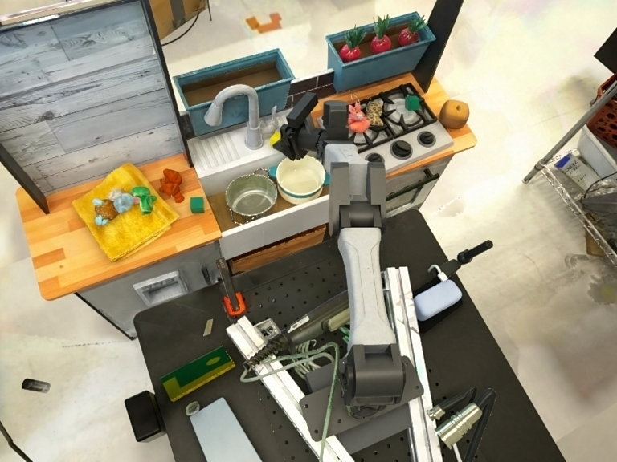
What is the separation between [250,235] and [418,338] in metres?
0.510

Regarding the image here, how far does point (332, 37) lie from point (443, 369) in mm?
801

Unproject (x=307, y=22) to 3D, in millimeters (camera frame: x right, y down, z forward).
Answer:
(-6, -959, 2202)

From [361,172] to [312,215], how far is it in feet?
1.368

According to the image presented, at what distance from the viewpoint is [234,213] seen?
118.4 centimetres

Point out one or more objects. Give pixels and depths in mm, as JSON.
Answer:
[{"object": "silver metal pot", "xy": [255, 189], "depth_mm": 1269}, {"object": "light blue-grey slab", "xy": [226, 429], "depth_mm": 786}, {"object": "red radish", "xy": [380, 46], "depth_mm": 1170}, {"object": "pale green-grey cable", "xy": [288, 366], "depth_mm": 722}, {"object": "yellow towel", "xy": [114, 233], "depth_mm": 1059}]

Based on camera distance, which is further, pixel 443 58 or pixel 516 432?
pixel 443 58

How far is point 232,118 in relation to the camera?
1144 mm

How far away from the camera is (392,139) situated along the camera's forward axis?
123.5cm

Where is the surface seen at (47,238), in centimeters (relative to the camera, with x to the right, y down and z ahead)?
(-58.0, 1.7, 106.5)

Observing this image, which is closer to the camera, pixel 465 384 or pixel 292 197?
pixel 465 384

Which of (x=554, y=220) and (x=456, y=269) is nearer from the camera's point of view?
(x=456, y=269)

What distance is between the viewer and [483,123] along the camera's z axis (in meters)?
2.040

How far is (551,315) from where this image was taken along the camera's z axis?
1.701m

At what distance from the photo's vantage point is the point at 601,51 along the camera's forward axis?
212.5 centimetres

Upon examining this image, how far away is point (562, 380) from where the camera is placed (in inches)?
63.27

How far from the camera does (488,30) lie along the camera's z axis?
89.68 inches

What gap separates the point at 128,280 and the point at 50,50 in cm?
52.7
